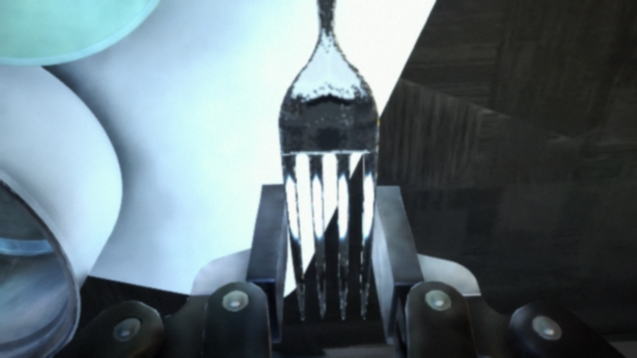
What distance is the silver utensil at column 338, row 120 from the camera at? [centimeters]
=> Depth: 11.2 cm.
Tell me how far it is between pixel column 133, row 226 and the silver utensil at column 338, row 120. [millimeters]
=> About 246 mm, straight-line.
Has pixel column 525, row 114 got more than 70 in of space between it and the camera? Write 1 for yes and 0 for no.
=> 0
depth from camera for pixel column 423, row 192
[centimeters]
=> Approximately 108.2 cm.
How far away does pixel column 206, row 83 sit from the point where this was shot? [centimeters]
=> 25.5 cm or so.
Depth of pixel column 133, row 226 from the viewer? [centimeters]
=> Roughly 31.3 cm.
